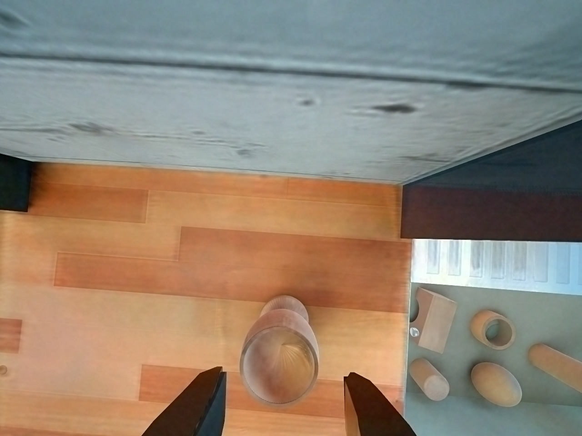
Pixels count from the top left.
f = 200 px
Prompt: Any idea how far the short wooden cylinder at [424, 379] is from the wooden ball at [488, 381] (mm)? Number only.
Response: 70

Prompt: Checking: how far is the wooden ball at [488, 381] from my camera right now (mm)? Number only.
Response: 227

Prompt: how far between the spot at [293, 244] and the wooden goblet cup at [269, 370]
[mm] Number only.
Response: 89

Prompt: Please verify whether the lens is less than 100 mm from the tall wooden cylinder at [563, 366]. (yes/no)
Response: no

Prompt: Quick sanity check: the wooden arch block at [432, 316] more than 500 mm out from the camera? (yes/no)
Response: no

Prompt: How far is the spot at [183, 246] from where the picture was taken (mm)? Number only.
Response: 174

Prompt: Estimate depth: the ring at [485, 318]. [mm] Number only.
Response: 245

Prompt: Check: the spot at [56, 136] nearer than 50 mm to camera? (yes/no)
Response: no

